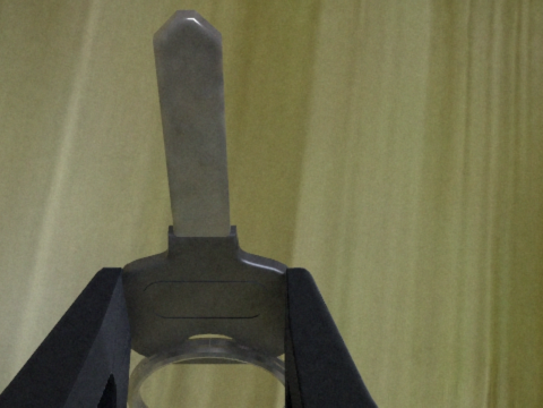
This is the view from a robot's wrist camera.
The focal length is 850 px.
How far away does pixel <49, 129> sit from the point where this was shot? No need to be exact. around 27 cm
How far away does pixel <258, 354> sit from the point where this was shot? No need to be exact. around 13 cm
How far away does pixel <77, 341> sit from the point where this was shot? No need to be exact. around 10 cm
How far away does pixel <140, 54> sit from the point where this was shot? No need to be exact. around 29 cm
